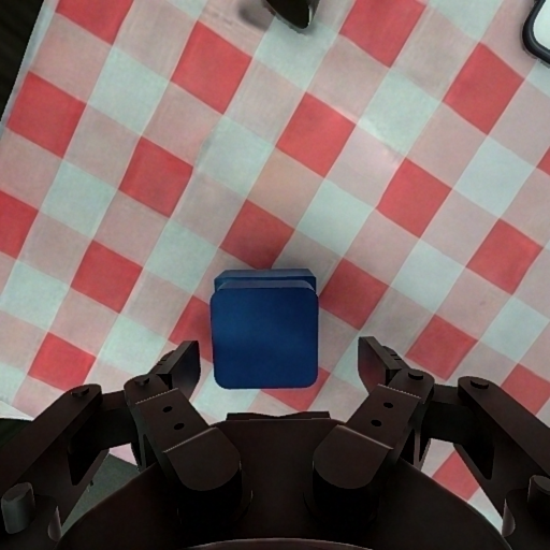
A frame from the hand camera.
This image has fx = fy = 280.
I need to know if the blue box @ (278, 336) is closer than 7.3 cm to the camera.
No
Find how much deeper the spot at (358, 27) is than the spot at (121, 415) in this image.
Approx. 8.6 cm
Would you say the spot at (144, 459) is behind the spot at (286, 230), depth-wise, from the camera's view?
No
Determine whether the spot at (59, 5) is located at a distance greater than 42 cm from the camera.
No
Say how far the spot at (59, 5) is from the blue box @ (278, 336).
Approx. 25.1 cm
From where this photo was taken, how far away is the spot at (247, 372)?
Approx. 16.0 cm
